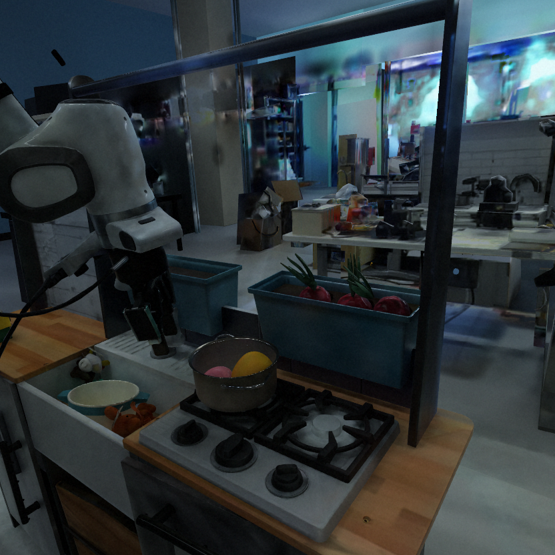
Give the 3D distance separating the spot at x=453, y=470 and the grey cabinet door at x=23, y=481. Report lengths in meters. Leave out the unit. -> 0.907
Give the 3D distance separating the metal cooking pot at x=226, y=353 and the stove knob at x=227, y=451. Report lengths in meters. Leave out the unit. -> 0.191
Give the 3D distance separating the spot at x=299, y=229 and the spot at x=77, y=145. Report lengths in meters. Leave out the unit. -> 1.409
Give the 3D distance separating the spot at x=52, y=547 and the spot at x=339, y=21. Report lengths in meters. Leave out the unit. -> 1.144
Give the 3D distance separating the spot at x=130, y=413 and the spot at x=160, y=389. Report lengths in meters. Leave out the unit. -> 0.069
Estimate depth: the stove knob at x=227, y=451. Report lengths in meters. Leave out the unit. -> 0.490
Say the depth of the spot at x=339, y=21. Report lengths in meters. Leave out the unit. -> 0.508
